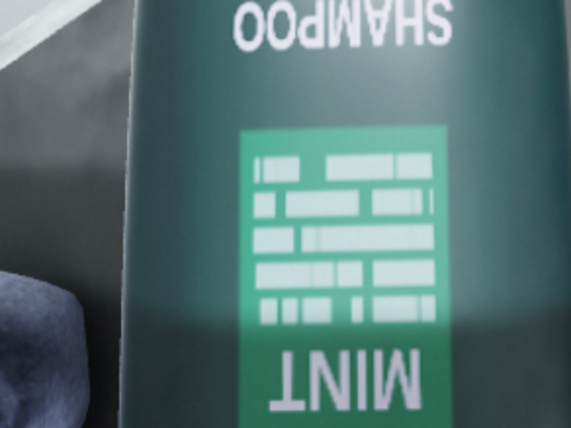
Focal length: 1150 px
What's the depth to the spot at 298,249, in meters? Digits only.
0.113
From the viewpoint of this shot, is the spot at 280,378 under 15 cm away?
yes
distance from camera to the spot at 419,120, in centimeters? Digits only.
11.3
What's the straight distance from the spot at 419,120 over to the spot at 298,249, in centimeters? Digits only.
1.7
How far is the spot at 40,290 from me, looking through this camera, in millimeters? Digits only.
238
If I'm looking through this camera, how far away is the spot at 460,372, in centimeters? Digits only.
10.9
